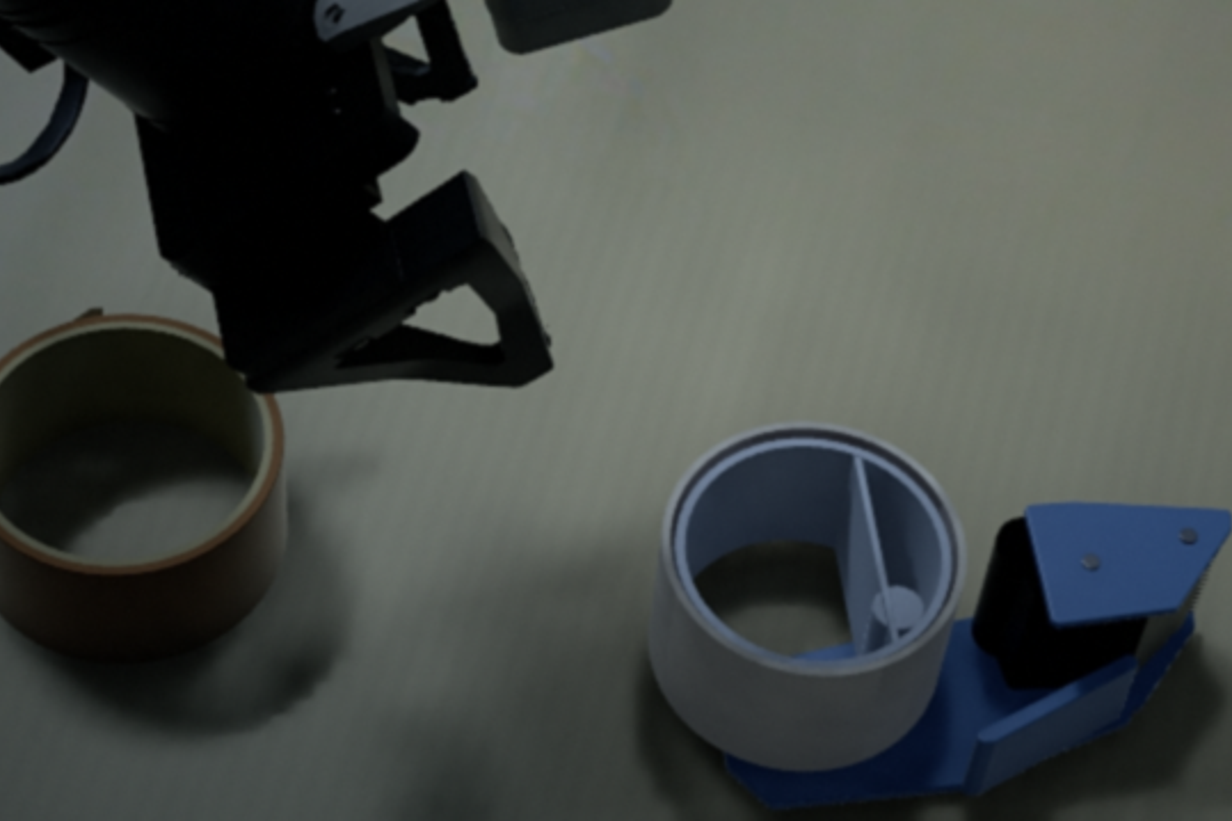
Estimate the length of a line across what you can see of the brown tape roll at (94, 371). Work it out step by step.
Physical size ≈ 9.6 cm
Edges: (126, 313), (126, 663)
Size in the image = 663 - 313 = 350 px
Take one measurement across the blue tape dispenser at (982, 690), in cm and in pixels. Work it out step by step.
Physical size ≈ 12.5 cm
Edges: (845, 802), (1210, 507)
Size in the image = √((1210 - 845)² + (802 - 507)²) = 469 px
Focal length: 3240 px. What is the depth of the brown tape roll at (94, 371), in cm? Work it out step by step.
Depth = focal length · physical size / size in the image = 3240 · 9.6 / 350 = 88.9 cm
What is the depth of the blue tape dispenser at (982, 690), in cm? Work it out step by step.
Depth = focal length · physical size / size in the image = 3240 · 12.5 / 469 = 86.4 cm
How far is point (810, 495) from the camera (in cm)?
88.8
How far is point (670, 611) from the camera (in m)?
0.844
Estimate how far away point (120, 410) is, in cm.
91.2
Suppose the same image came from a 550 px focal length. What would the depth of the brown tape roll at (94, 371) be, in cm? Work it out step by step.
Depth = focal length · physical size / size in the image = 550 · 9.6 / 350 = 15.1 cm
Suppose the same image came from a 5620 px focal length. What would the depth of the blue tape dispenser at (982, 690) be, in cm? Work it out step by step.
Depth = focal length · physical size / size in the image = 5620 · 12.5 / 469 = 149.8 cm
